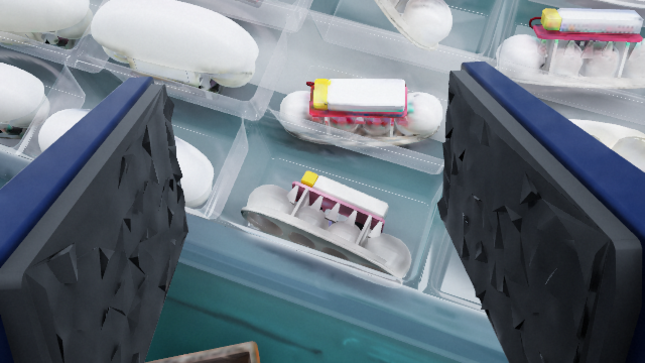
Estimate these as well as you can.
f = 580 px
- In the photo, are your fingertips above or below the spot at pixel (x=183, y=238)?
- above
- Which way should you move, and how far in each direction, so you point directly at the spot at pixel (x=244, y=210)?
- left: 2.1 centimeters, down: 5.7 centimeters
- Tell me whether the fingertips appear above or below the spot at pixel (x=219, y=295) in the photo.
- above
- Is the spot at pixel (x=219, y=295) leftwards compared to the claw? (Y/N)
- Y
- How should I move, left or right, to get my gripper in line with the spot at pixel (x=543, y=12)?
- right
